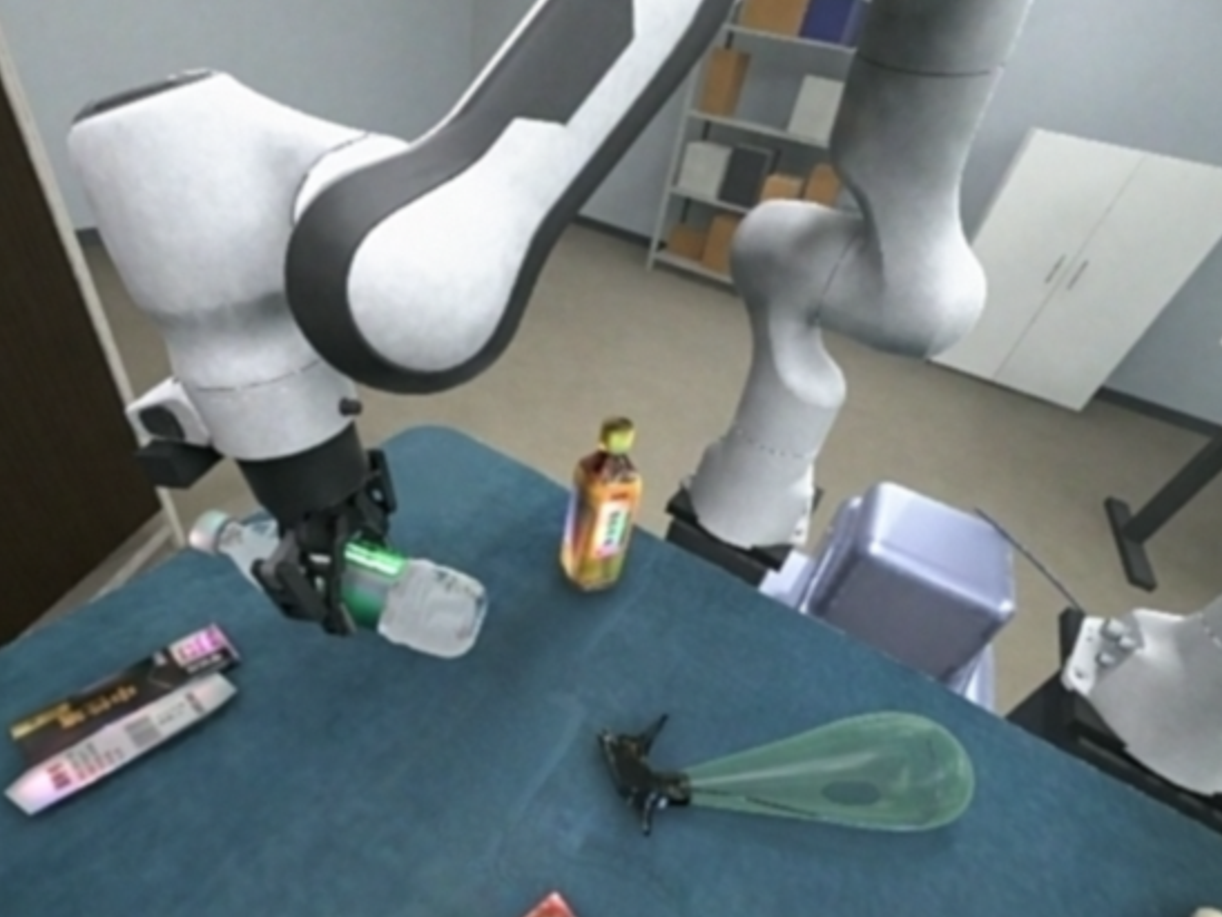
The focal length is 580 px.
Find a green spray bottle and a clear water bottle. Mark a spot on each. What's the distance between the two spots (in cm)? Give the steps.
Green spray bottle: at (910, 761), depth ≈ 46.9 cm
Clear water bottle: at (431, 596), depth ≈ 43.3 cm
Difference in the image plane ≈ 40.5 cm
Depth difference = 46.9 − 43.3 = 3.6 cm
Straight-line distance = √(difference in the image plane² + depth difference²) = √(40.5² + 3.6²) = 40.7 cm
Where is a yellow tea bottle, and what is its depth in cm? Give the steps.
Pixel: (598, 532)
Opposite edges: (566, 516), (630, 526)
Apparent size = √((630 − 566)² + (526 − 516)²) = 65 px
Physical size ≈ 7.1 cm
Distance from the camera = focal length × physical size ÷ apparent size = 580 × 7.1 ÷ 65 = 63.4 cm
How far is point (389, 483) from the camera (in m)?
0.473
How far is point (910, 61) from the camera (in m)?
0.422
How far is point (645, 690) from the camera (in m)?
0.581
